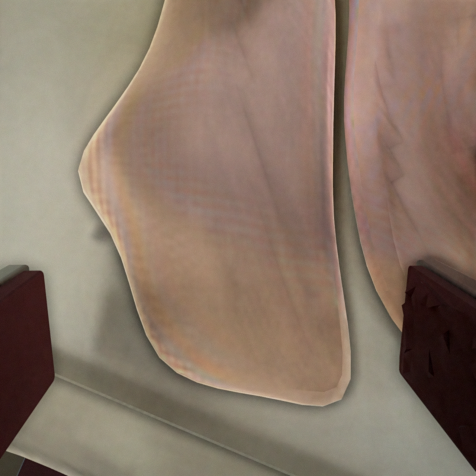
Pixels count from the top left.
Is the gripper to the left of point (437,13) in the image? yes
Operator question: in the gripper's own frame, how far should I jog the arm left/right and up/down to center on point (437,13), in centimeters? 5.1 centimeters to the right, 6.2 centimeters up
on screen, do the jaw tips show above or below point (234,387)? above
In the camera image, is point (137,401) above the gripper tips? no
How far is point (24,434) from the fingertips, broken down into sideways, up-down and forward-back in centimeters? 4.8 centimeters to the left, 3.5 centimeters down, 1.7 centimeters forward
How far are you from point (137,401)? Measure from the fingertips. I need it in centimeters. 3.4 centimeters
